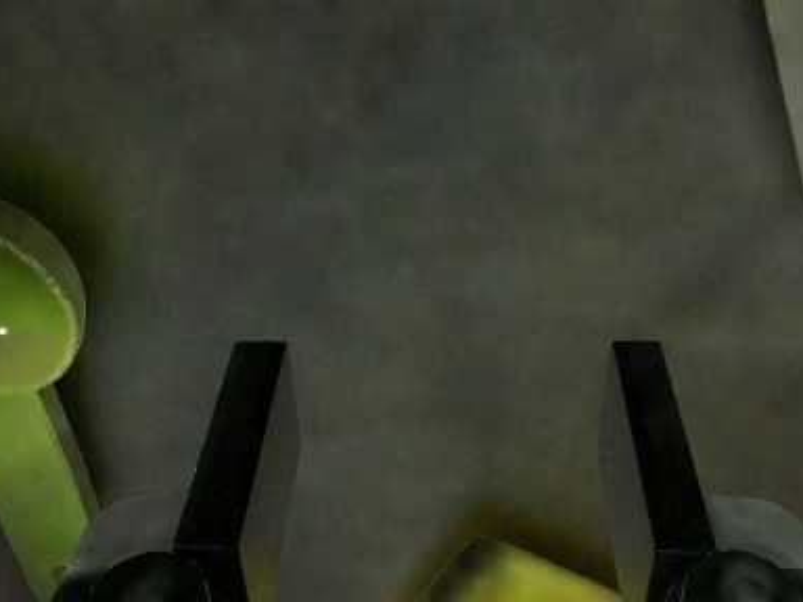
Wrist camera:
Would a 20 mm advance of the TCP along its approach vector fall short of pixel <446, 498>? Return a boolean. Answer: True
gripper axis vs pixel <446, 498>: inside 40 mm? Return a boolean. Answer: False
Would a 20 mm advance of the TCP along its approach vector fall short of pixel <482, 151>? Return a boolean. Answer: True
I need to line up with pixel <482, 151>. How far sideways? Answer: 6 mm to the right
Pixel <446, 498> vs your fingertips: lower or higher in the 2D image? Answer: Lower
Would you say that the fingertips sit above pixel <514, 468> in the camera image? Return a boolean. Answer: True
